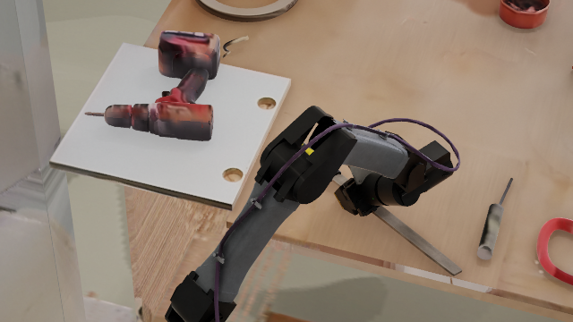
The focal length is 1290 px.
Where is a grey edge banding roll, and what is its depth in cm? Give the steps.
Pixel: (283, 5)
Endpoints: (205, 11), (287, 11)
Span in pixels = 287 - 205 = 82 px
Physical span ~ 17.0 cm
Depth = focal length * physical span / span in pixels = 1290 * 17.0 / 82 = 267.4 cm
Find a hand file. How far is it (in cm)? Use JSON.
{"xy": [409, 237], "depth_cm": 223.1}
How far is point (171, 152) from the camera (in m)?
2.372
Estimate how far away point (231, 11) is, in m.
2.675
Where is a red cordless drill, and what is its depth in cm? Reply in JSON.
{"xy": [190, 50], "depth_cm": 245.6}
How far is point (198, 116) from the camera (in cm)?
235.7
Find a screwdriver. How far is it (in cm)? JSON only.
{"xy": [490, 230], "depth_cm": 224.4}
